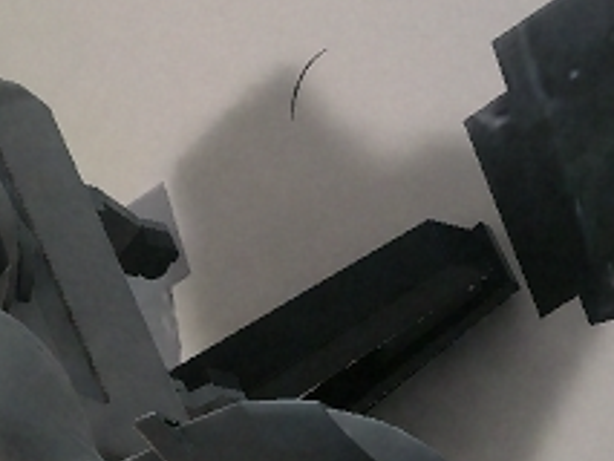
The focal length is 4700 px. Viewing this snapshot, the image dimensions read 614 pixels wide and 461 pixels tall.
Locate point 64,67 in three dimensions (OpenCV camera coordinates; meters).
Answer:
(-0.103, -0.070, 2.010)

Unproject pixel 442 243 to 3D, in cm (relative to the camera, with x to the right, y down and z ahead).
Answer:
(5.2, 0.5, 181.1)

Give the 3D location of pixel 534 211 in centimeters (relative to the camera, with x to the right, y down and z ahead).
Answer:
(8.9, -0.7, 183.6)

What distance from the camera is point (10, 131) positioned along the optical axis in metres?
1.791

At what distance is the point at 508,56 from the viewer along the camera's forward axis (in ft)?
6.137

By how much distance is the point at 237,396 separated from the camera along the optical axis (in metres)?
1.772

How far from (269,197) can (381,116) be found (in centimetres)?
5.9

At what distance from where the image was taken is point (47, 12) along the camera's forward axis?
79.82 inches

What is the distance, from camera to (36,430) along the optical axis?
4.143ft

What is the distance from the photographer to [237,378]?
1.823 metres

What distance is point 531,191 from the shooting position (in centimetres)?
184.0

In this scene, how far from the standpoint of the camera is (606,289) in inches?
70.97

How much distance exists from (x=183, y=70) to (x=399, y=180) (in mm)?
134

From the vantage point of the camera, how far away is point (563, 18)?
1.861 meters
